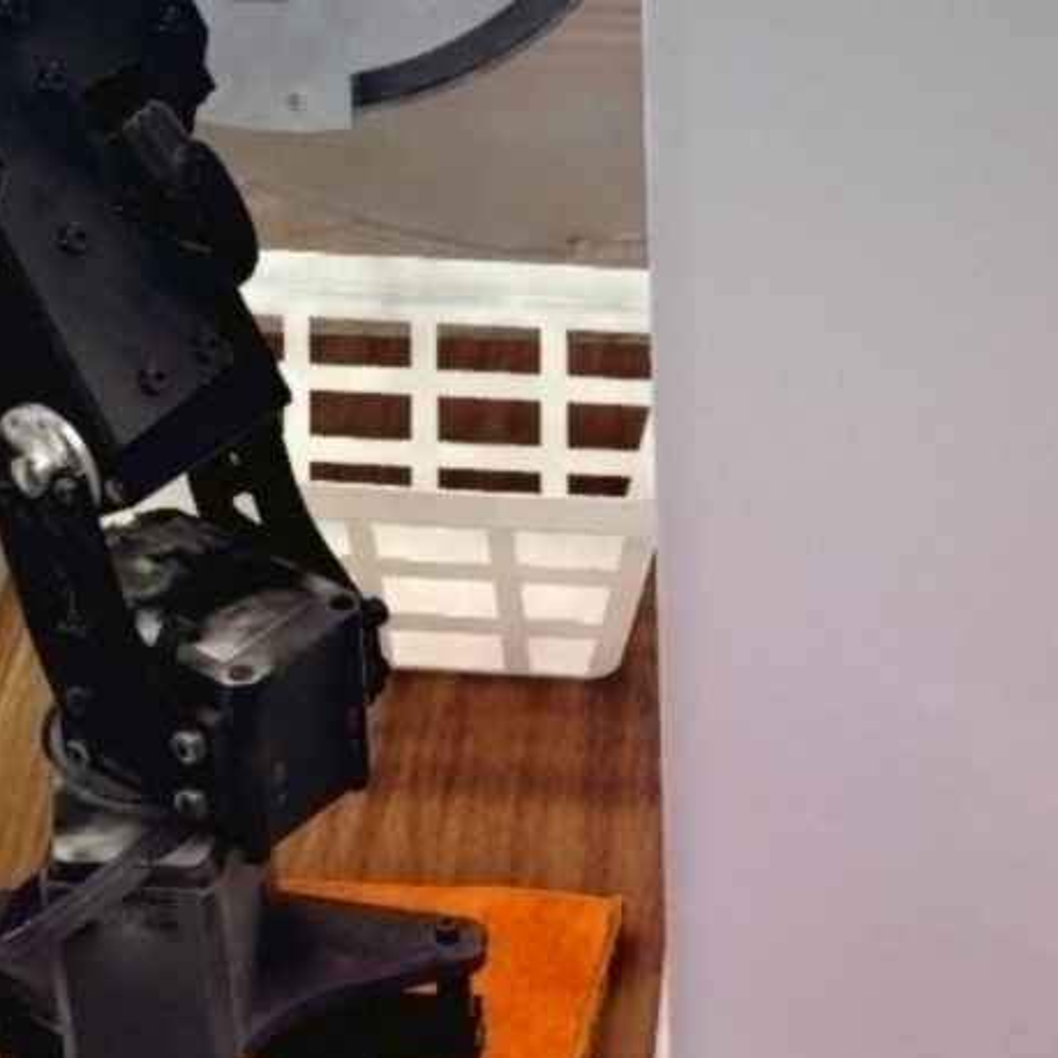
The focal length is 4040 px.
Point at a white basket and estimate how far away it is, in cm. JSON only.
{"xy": [419, 541], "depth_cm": 96.3}
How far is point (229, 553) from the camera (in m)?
0.640
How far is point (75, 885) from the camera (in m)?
0.633
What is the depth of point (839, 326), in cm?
57.1
